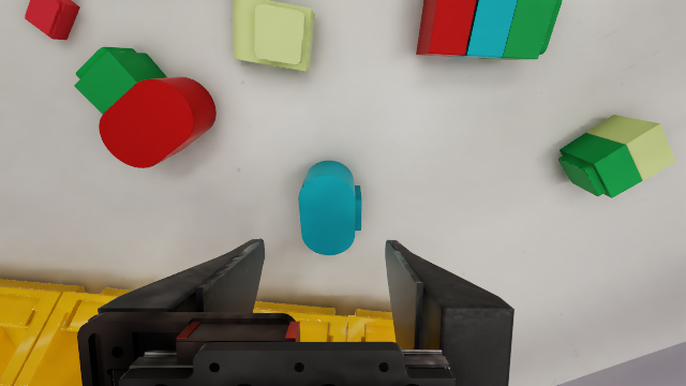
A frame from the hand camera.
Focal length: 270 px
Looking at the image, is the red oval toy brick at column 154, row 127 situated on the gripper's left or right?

left

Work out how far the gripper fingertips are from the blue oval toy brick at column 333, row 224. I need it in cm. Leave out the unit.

3.8

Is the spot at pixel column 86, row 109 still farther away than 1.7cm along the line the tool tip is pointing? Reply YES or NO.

YES.

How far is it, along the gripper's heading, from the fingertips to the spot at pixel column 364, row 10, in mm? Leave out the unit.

20

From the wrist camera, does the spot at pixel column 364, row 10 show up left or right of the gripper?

right

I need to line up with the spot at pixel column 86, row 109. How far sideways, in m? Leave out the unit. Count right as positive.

-0.170

